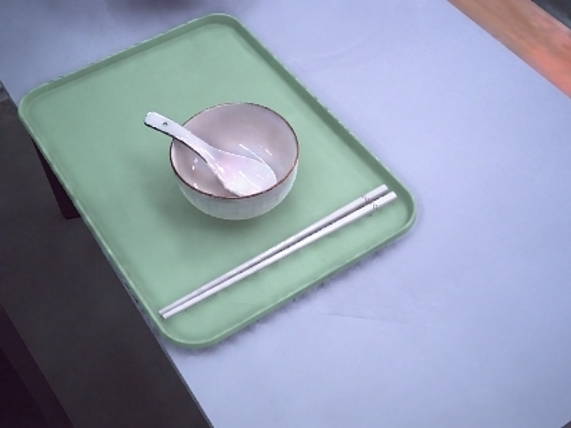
Q: Find the depth of the white chopstick near (372, 193). I need it in centimeters.
A: about 74.7 centimeters
Q: What's the depth of the spot at pixel (229, 253) in this frame in centimeters?
A: about 71.9 centimeters
Q: Find out if the white soup spoon near (254, 174) is farther than 60 centimeters from the camera
(yes/no)
A: yes
Q: what is distance of the spot at pixel (256, 348) to the camera
I need it in centimeters.
A: about 66.2 centimeters
Q: How far does the camera sit from the spot at pixel (324, 246) in centimeters?
A: about 72.0 centimeters
Q: How far does the camera sit from the spot at pixel (412, 246) in centimeters?
A: about 72.2 centimeters
Q: In the actual world, the white soup spoon near (254, 174) is how far from the white chopstick near (372, 193) in centimeters?
A: about 11.3 centimeters
Q: Estimate, in the real 3D scene, the distance from the spot at pixel (527, 329) to the spot at pixel (506, 321). I need it in centimeters.
A: about 1.9 centimeters
